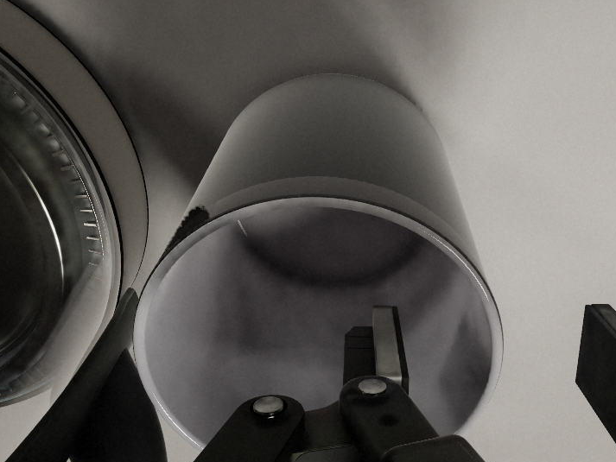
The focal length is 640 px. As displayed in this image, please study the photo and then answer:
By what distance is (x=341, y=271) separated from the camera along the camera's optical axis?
0.251m

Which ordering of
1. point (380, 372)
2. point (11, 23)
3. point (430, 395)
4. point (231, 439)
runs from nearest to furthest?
point (231, 439) < point (380, 372) < point (430, 395) < point (11, 23)

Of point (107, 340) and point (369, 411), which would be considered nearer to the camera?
point (369, 411)

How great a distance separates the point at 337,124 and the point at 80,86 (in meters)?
0.091

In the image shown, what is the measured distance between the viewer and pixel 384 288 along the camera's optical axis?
0.793 feet

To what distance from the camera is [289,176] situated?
14.3 cm

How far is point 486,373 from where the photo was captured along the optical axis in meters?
0.153

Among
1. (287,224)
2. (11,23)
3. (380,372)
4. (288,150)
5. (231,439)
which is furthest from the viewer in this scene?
(287,224)

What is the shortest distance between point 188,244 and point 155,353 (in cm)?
3.8

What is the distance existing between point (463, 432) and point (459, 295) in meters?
0.043

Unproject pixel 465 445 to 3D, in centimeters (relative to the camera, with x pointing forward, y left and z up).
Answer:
(9.2, -2.3, -3.1)

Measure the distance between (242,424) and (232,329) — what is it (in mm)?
101

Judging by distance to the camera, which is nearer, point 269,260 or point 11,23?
point 11,23

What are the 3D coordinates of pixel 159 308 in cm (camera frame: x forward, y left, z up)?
(16.2, 3.7, -1.9)

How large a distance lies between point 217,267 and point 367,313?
5.7 centimetres

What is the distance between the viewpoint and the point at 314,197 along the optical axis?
0.132m

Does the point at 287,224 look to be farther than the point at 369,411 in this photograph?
Yes

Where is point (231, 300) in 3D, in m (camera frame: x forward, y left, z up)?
(0.217, 0.026, -0.023)

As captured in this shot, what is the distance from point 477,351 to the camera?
162 mm

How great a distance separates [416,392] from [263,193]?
84 mm

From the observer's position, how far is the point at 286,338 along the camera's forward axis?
22.1cm

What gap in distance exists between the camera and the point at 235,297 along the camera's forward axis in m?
0.220

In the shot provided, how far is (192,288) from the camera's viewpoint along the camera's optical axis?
0.634 feet
